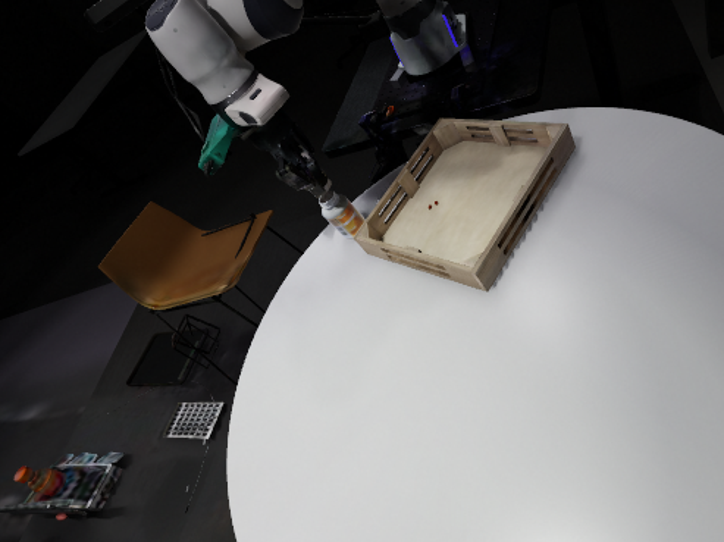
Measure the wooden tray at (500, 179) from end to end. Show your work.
True size ~ 30.7 cm
Edge pixels: (417, 270), (508, 120)
Size in pixels = sqrt((508 - 417)**2 + (270 - 120)**2) = 175 px
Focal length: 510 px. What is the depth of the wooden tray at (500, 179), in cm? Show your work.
Distance = focal length * true size / size in pixels = 510 * 30.7 / 175 = 89.5 cm
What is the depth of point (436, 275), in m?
0.827
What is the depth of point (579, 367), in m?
0.631
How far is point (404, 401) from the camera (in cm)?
72.6
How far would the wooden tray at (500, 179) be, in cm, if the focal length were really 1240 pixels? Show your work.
Distance = focal length * true size / size in pixels = 1240 * 30.7 / 175 = 217.5 cm
